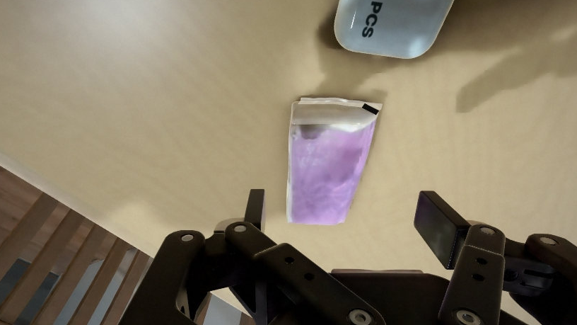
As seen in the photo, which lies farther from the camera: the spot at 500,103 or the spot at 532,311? The spot at 500,103
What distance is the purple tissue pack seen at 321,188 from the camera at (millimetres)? About 229mm
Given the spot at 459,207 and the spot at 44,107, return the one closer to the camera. The spot at 44,107
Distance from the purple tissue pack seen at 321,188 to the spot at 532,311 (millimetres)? About 140mm
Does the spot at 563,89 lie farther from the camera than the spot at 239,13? Yes
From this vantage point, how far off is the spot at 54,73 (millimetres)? About 188mm
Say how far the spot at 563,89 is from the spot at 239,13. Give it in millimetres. About 207mm
